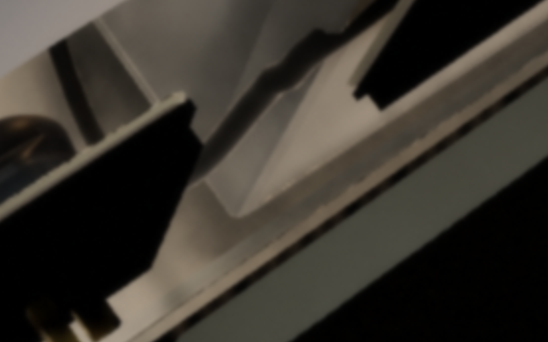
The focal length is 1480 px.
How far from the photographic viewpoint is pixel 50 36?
163 mm

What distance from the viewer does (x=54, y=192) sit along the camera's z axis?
21.6 cm

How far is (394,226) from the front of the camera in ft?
4.217

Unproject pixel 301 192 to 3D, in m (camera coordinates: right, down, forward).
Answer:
(0.009, 0.007, 0.485)

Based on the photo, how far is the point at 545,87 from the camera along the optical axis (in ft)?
4.422

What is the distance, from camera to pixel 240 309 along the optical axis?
4.070 ft

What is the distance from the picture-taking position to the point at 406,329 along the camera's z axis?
1.416 metres

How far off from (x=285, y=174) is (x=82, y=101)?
0.068 meters

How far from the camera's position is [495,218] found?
1465 mm

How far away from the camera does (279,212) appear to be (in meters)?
0.482

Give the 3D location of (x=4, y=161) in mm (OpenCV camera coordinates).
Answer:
(-45, -2, 250)

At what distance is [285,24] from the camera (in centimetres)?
33.0

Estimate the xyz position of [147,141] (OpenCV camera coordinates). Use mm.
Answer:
(-19, -4, 222)
